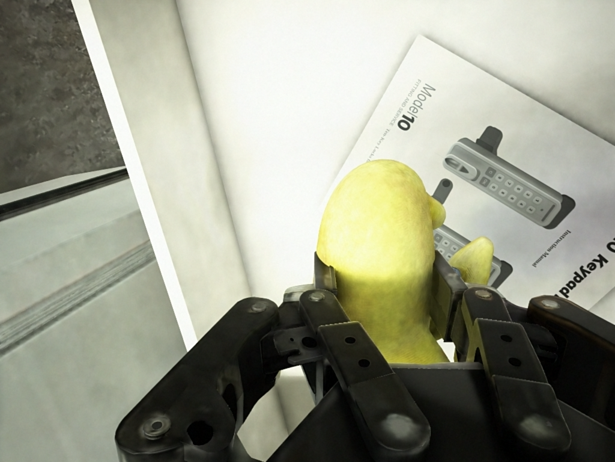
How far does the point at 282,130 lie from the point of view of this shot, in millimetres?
I'd estimate 331 mm.
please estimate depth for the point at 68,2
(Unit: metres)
Roughly 1.174 m.
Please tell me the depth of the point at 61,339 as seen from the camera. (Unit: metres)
Close to 0.336 m.
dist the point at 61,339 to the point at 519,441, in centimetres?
It's about 36.4 cm.
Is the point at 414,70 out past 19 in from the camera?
No.
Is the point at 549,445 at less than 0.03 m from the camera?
No.
